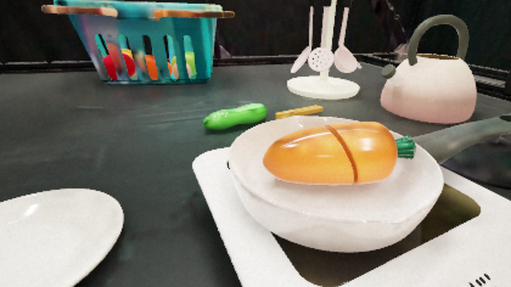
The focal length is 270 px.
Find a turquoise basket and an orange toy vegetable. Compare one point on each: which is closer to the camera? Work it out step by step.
Turquoise basket: at (130, 18), depth ≈ 39.2 cm
Orange toy vegetable: at (370, 145), depth ≈ 13.4 cm
Comparison: 13.4 < 39.2
Closer to the camera: orange toy vegetable
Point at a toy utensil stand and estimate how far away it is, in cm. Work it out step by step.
Pixel: (327, 89)
Edges: (287, 84), (357, 84)
Size in pixels = 357 − 287 = 70 px
Actual size ≈ 12.8 cm
Distance = focal length × actual size ÷ size in pixels = 270 × 12.8 ÷ 70 = 49.4 cm
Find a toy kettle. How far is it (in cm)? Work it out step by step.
Pixel: (408, 89)
Edges: (428, 18), (428, 122)
Size in pixels = 122 − 18 = 104 px
Actual size ≈ 12.9 cm
Distance = focal length × actual size ÷ size in pixels = 270 × 12.9 ÷ 104 = 33.5 cm
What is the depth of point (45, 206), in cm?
17.3
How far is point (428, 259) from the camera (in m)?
0.112
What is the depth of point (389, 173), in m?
0.139
